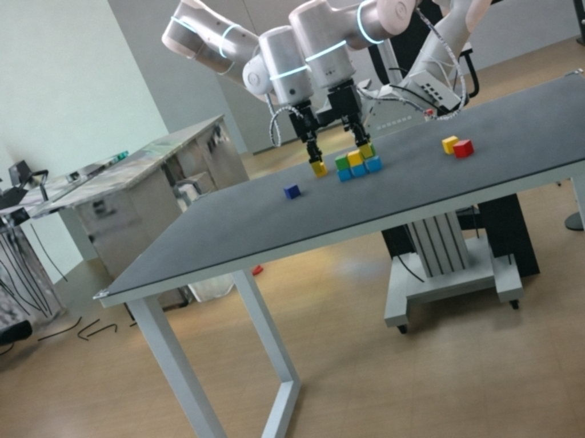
> Camera-to-red cube seen at (460, 147) range? No need to be exact.
4 feet
> how far is it the red cube seen at (460, 147) to the spot at (159, 383)
No need to be exact.
6 feet
> depth check: the spot at (571, 335) vs the spot at (551, 118), which is farther
the spot at (571, 335)
> What's the camera depth reading for the spot at (159, 383)? No need to be exact.
9 feet
